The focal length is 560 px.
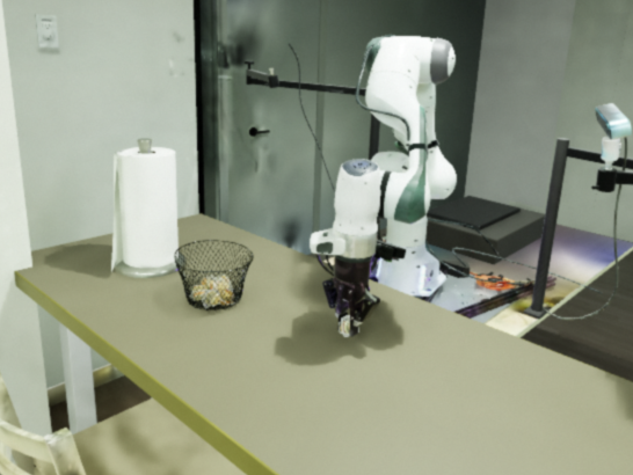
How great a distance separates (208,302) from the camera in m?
1.266

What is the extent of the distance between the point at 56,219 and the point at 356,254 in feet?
5.292

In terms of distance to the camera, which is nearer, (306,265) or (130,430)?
(130,430)

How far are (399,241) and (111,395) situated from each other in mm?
1638

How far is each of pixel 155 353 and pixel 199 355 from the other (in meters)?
0.084

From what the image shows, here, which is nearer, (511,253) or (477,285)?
(477,285)

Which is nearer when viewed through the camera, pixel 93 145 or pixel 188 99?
pixel 93 145

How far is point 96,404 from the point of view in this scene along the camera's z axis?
2.455m

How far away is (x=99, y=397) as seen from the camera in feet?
8.201

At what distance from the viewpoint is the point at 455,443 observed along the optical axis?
0.883 metres

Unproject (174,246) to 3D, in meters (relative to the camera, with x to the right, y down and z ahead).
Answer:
(-0.371, 0.021, 1.486)

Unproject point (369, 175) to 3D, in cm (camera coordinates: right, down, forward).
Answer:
(9.8, -11.5, 101.7)

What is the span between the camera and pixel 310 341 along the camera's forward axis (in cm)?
116.6

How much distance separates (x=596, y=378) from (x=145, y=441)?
99.1 cm

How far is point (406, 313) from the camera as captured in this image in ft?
4.244

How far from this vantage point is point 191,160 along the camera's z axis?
102.85 inches

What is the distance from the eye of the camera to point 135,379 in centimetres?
108.3

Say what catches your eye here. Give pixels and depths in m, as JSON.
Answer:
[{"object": "silver paper towel holder", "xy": [147, 271], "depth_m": 1.443}, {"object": "black basket", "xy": [189, 299], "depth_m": 1.291}, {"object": "white paper towel roll", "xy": [152, 190], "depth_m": 1.389}]
